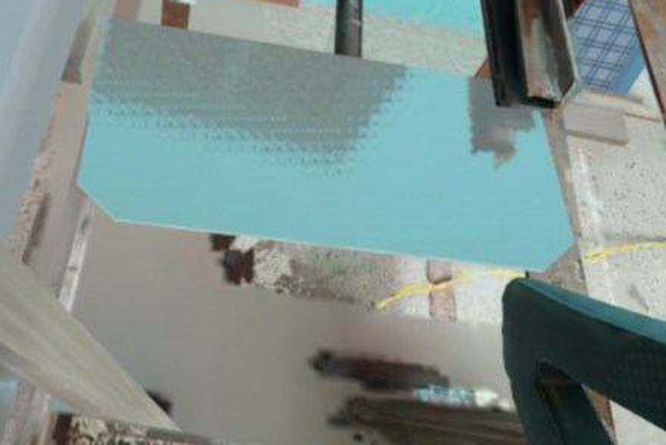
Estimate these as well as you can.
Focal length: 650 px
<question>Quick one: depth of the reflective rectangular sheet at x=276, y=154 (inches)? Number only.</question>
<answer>18.8</answer>
